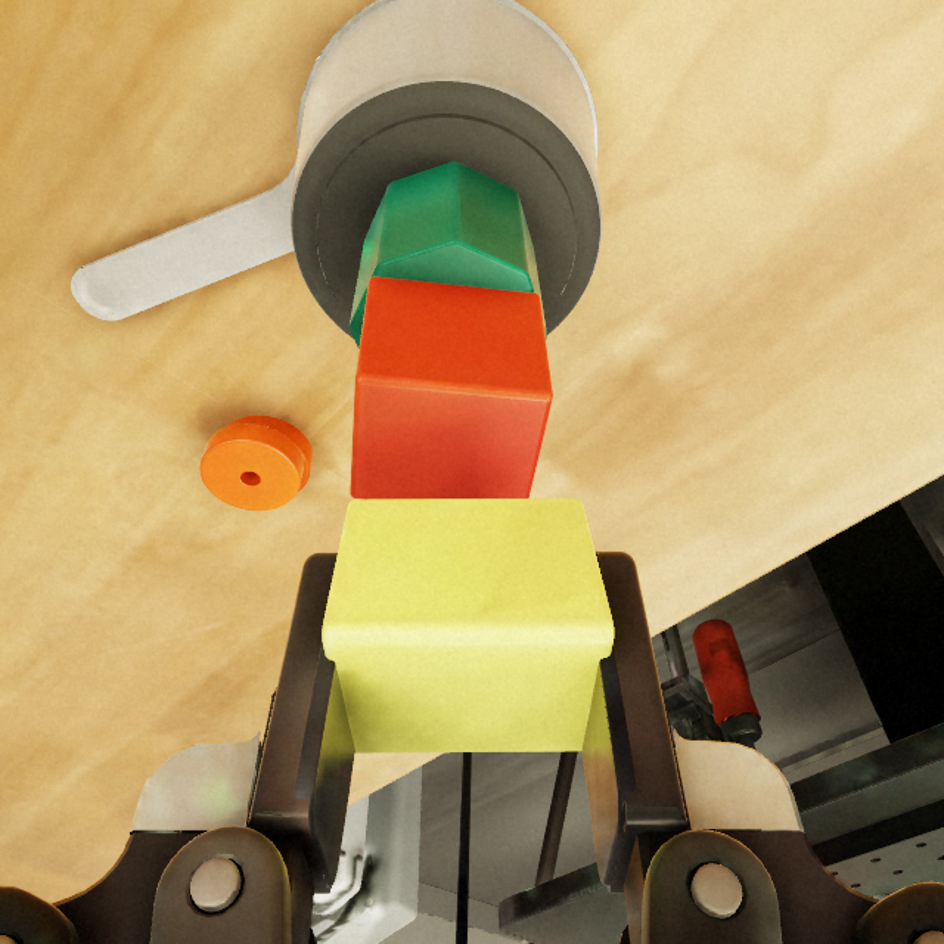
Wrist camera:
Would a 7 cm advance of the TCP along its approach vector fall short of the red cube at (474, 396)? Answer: no
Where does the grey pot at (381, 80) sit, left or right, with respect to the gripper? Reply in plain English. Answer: Aligning the TCP with the grey pot requires a shift to the left.
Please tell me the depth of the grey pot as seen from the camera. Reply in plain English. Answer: The grey pot has a depth from the camera of 16.9 cm.
